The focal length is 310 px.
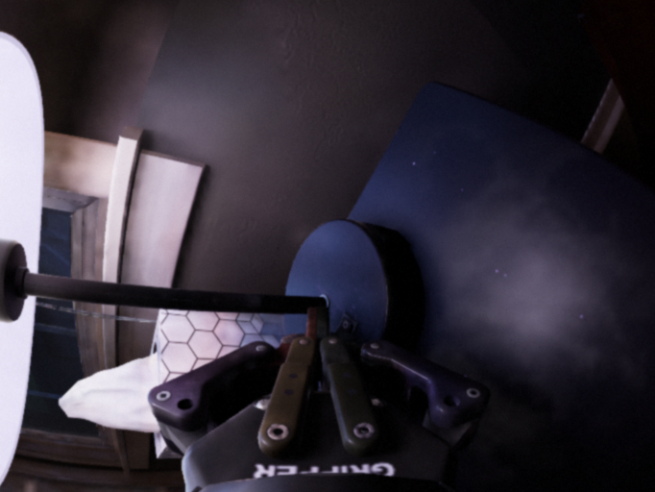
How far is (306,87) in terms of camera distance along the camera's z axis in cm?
27.4

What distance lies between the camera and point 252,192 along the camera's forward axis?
32.2 centimetres

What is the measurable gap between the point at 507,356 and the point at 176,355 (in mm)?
217

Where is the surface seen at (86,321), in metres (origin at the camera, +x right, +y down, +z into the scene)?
(-0.370, 0.116, 0.371)

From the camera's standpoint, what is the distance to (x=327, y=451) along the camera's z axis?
3.04 inches

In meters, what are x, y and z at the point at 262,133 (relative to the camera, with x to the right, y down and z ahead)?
(-0.063, -0.110, 0.287)

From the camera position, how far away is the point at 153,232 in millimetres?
289

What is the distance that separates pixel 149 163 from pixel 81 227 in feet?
0.494

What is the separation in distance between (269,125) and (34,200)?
0.736ft

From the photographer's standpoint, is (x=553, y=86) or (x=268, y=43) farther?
(x=553, y=86)

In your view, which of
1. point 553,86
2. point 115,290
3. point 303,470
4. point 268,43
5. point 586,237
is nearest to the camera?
point 303,470

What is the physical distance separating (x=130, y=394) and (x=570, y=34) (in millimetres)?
758

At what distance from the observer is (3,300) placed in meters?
0.083

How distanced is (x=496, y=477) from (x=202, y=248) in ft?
1.127

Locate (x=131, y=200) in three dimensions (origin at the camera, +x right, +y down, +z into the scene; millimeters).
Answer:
(-190, -45, 259)

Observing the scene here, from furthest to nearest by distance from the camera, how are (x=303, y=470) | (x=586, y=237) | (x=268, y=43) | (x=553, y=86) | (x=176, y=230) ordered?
(x=553, y=86) → (x=176, y=230) → (x=268, y=43) → (x=586, y=237) → (x=303, y=470)

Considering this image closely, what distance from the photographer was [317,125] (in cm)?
30.3

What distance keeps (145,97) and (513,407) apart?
341mm

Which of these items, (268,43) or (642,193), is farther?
(268,43)

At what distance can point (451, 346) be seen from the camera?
0.519ft

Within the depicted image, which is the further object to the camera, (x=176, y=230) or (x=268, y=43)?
(x=176, y=230)

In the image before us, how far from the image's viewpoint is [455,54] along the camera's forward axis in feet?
0.991

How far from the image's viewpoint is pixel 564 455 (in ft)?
0.296
